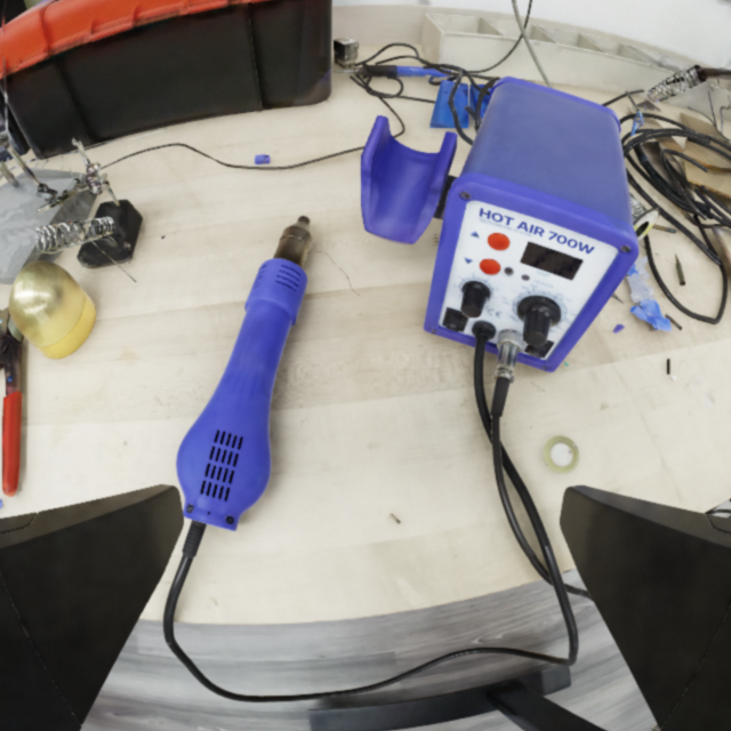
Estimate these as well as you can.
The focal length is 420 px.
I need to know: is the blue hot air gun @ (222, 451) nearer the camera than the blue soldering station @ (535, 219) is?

No.

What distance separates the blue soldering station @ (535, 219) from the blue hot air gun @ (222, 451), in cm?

20.2 cm.

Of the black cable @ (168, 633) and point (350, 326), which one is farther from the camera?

Point (350, 326).

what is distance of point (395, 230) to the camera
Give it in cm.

25.0 cm.

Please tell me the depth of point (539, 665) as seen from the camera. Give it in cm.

90.1 cm.

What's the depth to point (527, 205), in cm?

17.3 cm.

